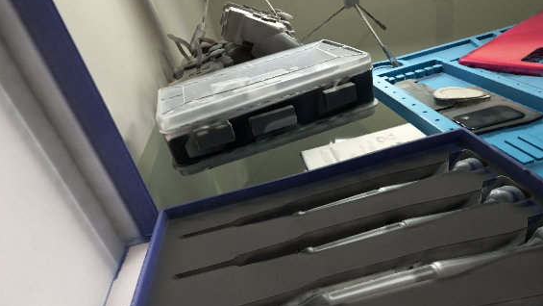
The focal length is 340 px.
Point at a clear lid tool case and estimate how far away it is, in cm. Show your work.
Pixel: (286, 85)
Opposite edges: (162, 135), (372, 69)
Apparent span = √((372 − 162)² + (135 − 69)²) = 220 px
Physical span ≈ 15.0 cm
Distance = focal length × physical span ÷ apparent span = 340 × 15.0 ÷ 220 = 23.2 cm
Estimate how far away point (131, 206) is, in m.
0.176
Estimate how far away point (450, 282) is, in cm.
10.3
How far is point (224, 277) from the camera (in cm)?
12.4
